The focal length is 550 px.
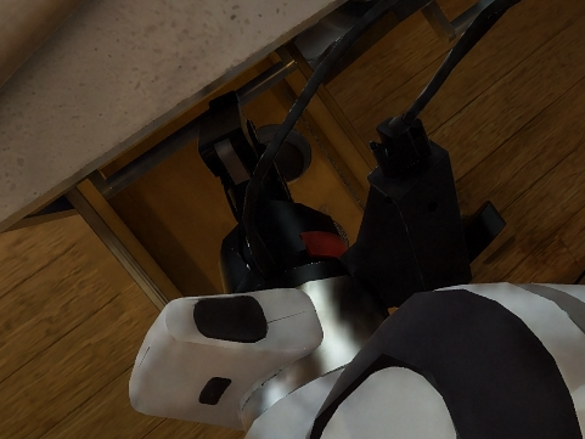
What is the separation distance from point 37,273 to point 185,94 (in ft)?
3.283

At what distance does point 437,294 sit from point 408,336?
0.064 feet

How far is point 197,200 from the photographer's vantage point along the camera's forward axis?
648 millimetres

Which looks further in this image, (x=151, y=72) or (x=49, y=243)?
(x=49, y=243)

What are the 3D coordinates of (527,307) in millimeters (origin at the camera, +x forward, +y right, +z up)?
(169, 74, -28)

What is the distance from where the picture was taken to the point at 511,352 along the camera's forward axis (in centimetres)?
15.4

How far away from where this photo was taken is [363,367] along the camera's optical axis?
7.17 inches

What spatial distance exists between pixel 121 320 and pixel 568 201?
1.117 m

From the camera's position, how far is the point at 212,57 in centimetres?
34.1

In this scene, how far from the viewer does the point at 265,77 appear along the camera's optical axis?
416 millimetres

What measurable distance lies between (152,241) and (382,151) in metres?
0.462

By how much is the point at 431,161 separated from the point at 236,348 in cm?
11.6

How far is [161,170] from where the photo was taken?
64.0 cm

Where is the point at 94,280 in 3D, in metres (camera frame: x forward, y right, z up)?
(1.231, -0.408, -0.123)

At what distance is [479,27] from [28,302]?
1.215 metres

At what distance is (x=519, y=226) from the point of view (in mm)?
1362

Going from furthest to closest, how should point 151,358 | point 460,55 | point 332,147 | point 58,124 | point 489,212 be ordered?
1. point 489,212
2. point 332,147
3. point 58,124
4. point 151,358
5. point 460,55

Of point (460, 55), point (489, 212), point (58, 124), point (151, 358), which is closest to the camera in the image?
point (460, 55)

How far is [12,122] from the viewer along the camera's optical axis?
0.329 metres

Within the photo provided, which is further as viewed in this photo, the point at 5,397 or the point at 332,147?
the point at 5,397

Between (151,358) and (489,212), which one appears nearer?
(151,358)

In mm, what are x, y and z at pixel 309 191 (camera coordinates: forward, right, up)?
(666, 22, 34)

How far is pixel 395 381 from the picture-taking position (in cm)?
17.1
